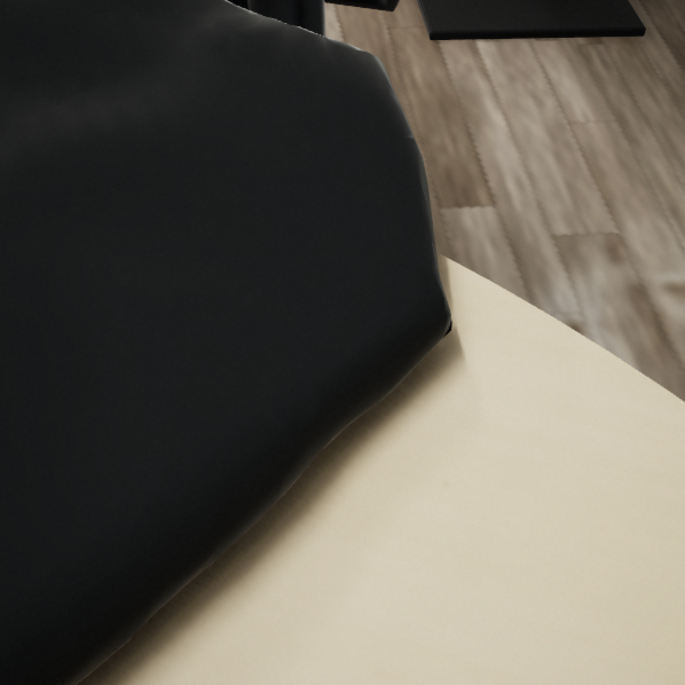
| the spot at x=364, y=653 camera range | 23 cm |
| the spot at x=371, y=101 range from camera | 32 cm |
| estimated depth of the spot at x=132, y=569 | 21 cm |
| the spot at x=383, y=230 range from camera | 29 cm |
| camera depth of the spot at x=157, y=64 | 34 cm |
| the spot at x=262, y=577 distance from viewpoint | 24 cm |
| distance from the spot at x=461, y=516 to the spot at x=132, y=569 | 8 cm |
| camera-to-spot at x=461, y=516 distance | 25 cm |
